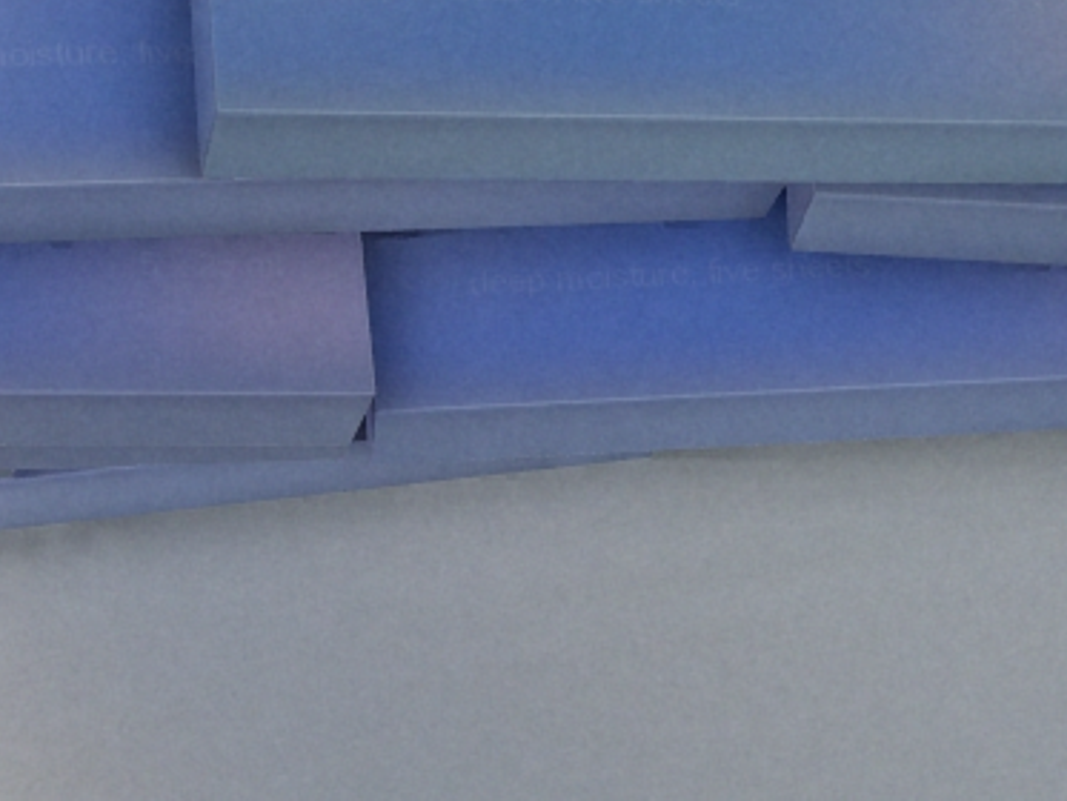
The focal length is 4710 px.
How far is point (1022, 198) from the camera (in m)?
0.668
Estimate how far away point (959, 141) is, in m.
0.654
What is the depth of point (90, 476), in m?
0.695
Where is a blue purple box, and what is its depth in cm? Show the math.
Pixel: (64, 341)
Endpoints: (151, 238), (151, 445)
Size in the image = 445 - 238 = 207 px
Actual size ≈ 2.9 cm
Distance = focal length · actual size / size in the image = 4710 · 2.9 / 207 = 66.0 cm
